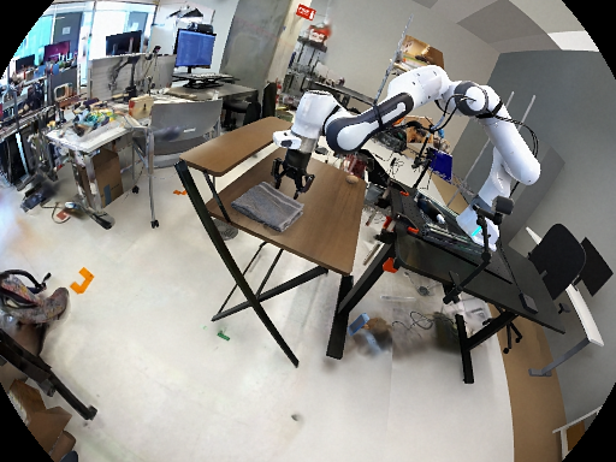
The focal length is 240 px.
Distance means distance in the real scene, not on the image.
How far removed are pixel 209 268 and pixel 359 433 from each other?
1.196m

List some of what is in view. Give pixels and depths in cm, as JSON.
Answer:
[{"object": "chair", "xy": [169, 119], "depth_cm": 100.7}, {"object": "grey towel", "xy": [284, 211], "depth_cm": 68.2}]

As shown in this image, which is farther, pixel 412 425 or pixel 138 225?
pixel 138 225

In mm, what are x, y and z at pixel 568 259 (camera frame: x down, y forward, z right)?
(204, 942, 1881)

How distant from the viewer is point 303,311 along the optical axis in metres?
1.281

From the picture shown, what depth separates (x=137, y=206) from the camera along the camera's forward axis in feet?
4.672

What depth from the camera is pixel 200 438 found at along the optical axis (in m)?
0.621

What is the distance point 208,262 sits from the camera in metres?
1.312

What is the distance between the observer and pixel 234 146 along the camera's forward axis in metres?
0.666

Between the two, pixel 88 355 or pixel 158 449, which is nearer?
pixel 158 449

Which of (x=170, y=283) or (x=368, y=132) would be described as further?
(x=170, y=283)

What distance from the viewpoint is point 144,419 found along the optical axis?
0.582 meters

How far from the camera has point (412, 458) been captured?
0.714 metres

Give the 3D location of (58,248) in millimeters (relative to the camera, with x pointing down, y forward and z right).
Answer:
(112, 904, -1606)

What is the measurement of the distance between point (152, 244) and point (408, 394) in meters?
1.756

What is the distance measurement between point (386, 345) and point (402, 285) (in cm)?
57.4

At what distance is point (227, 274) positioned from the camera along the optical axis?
4.259 ft

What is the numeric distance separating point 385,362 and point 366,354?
13.3 cm
